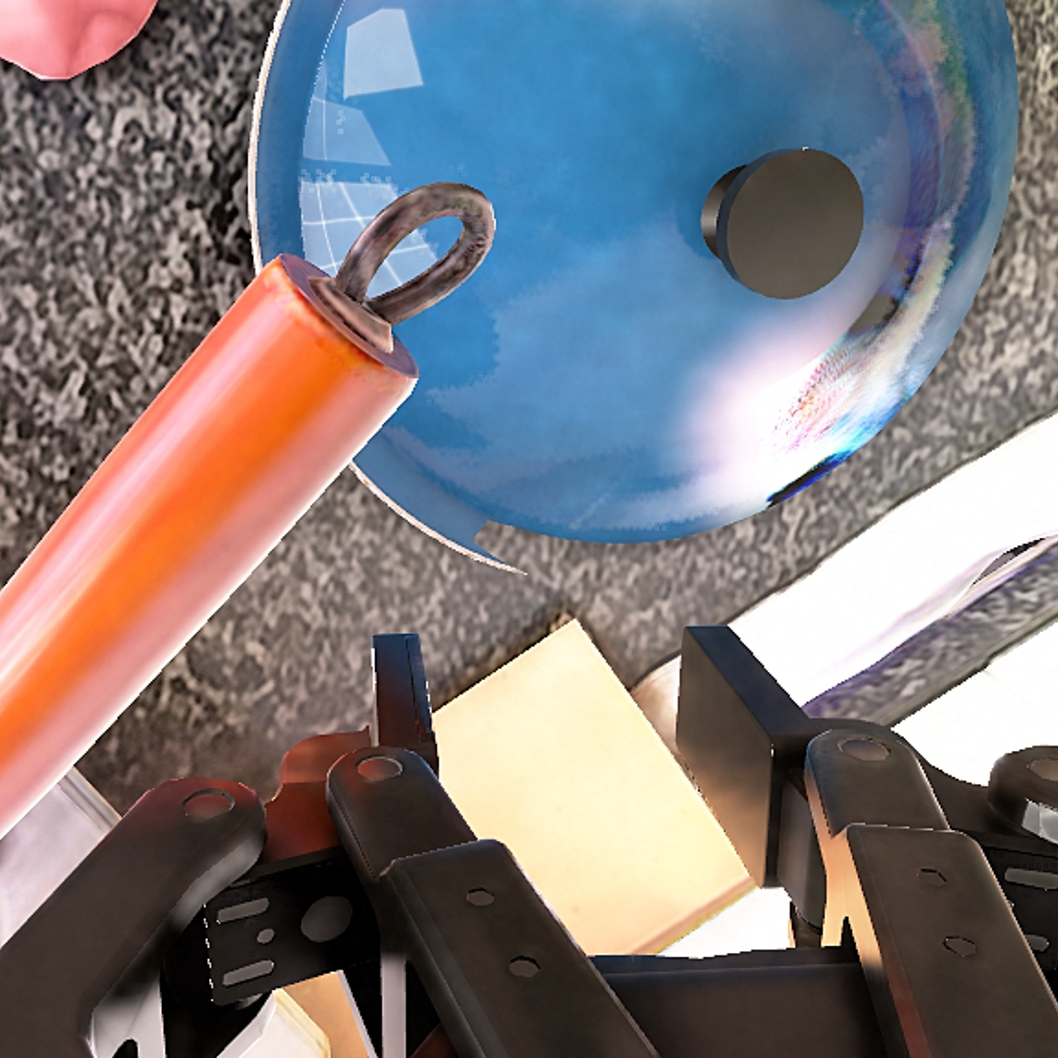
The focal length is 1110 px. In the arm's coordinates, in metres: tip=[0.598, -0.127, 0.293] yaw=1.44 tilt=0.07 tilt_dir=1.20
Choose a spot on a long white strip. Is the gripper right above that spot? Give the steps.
Long white strip: at (1009, 506)
Where the gripper would land: (377, 363)
Error right in the image ≈ 0.268 m
Error up in the image ≈ -0.069 m
Image right, in the arm's axes = (cos(yaw), sin(yaw)) = (cos(1.44), sin(1.44)) = (0.130, 0.991)
Image up, in the arm's axes = (-sin(yaw), cos(yaw)) = (-0.991, 0.130)
Move = error right × image right + error up × image up = 0.268 × (0.130, 0.991) + (-0.069) × (-0.991, 0.130) = (0.103, 0.257) m
Goal = tip + move = (0.598, -0.127) + (0.103, 0.257) = (0.701, 0.130) m
Length of the move = √(0.103² + 0.257²) = 0.277 m
Lined up (within 0.02 m)? 0.277 ≥ 0.02, so no
